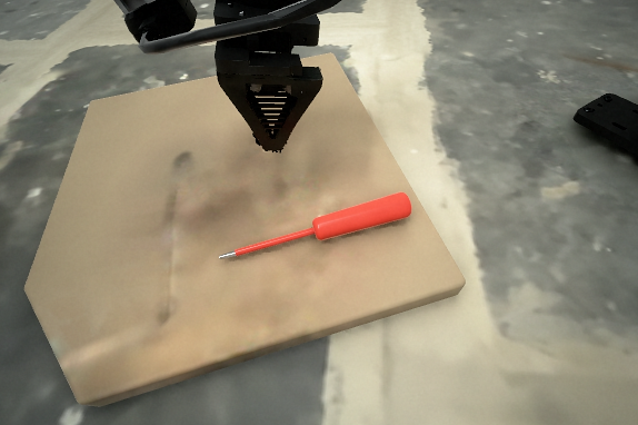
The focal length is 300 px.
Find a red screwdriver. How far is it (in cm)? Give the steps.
Position in the image: (402, 206)
Opposite edges: (218, 257), (411, 202)
Size in the image = √((411 − 218)² + (257 − 202)²) = 201 px
Physical size ≈ 17.5 cm
Depth = focal length × physical size ÷ size in the image = 300 × 17.5 ÷ 201 = 26.1 cm
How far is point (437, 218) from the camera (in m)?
0.31
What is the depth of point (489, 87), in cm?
44.5
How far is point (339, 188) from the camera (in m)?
0.31
